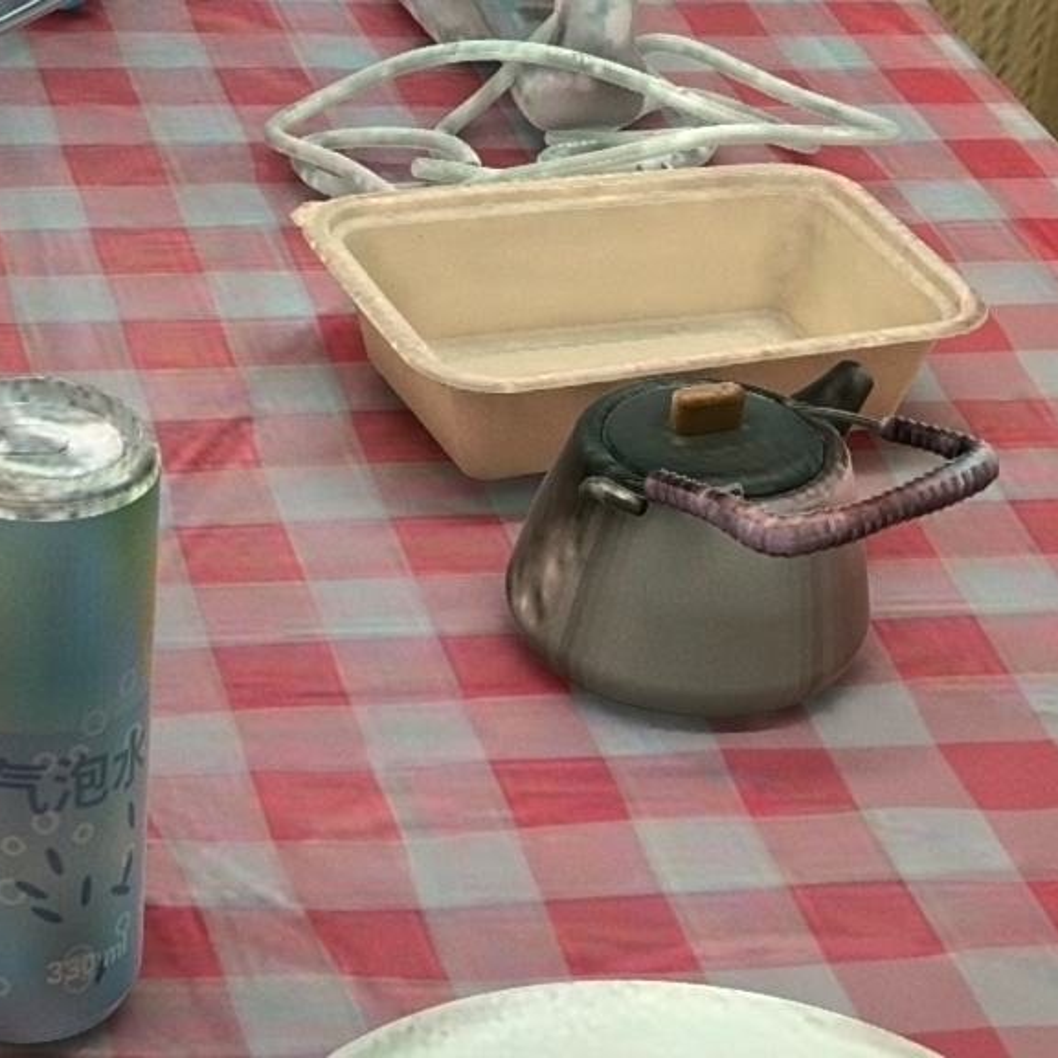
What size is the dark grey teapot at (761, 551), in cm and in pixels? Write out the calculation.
True size ~ 9.6 cm
Endpoints: (571, 431), (868, 619)
Size in pixels = sqrt((868 - 571)**2 + (619 - 431)**2) = 352 px
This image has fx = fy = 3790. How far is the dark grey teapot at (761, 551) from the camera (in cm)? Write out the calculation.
Depth = focal length * true size / size in pixels = 3790 * 9.6 / 352 = 103.4 cm
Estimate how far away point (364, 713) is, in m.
1.001
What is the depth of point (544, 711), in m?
1.011
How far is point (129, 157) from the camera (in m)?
1.273
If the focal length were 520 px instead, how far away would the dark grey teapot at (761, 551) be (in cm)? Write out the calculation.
Depth = focal length * true size / size in pixels = 520 * 9.6 / 352 = 14.2 cm
